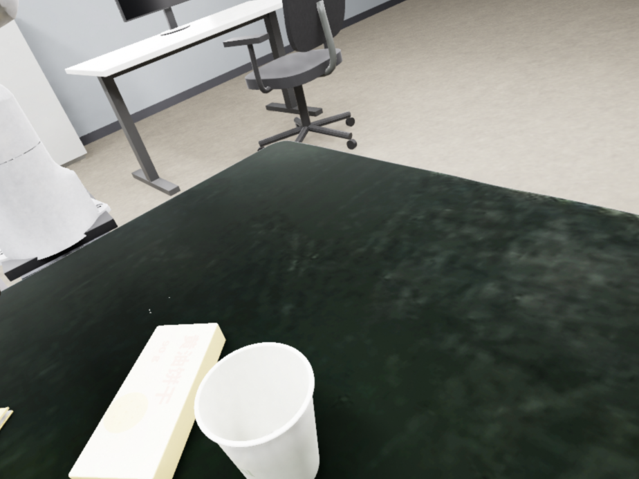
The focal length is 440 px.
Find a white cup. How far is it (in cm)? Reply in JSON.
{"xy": [276, 403], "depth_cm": 31.8}
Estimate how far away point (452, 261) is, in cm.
44.1
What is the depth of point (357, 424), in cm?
32.5
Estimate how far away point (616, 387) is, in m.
0.299
